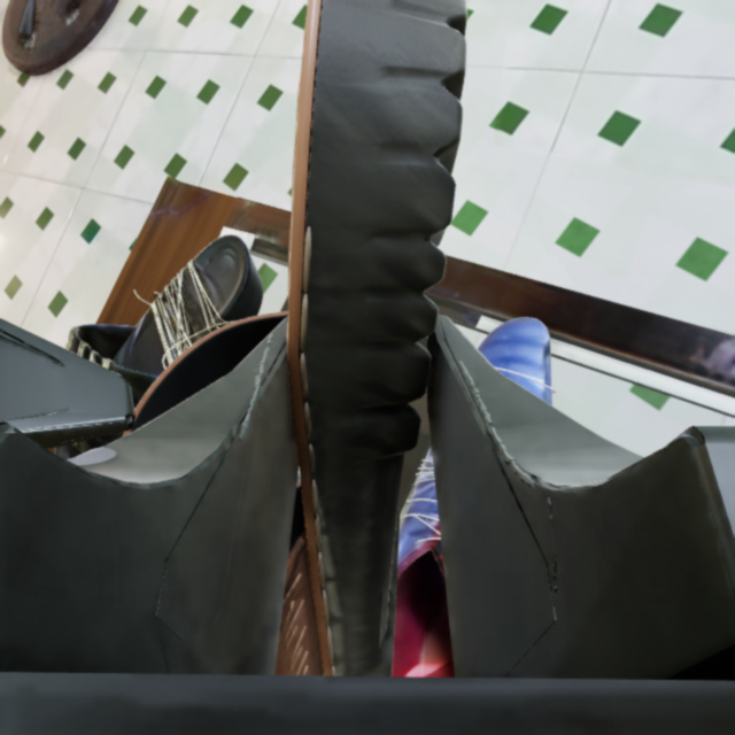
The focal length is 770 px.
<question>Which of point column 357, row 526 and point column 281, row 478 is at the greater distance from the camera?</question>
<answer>point column 357, row 526</answer>
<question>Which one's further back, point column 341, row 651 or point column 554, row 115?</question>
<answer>point column 554, row 115</answer>
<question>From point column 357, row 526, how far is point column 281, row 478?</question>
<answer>approx. 0.031 meters</answer>
